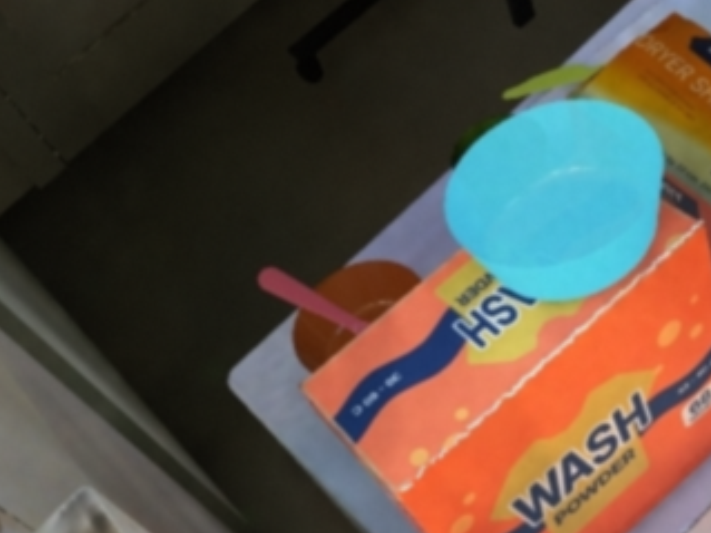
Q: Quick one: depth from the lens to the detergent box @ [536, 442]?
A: 0.6 metres
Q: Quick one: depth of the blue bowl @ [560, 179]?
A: 0.6 metres
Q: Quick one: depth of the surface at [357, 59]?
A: 2.6 metres
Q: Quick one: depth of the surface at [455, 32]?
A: 2.6 metres
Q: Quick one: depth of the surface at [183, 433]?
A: 2.1 metres
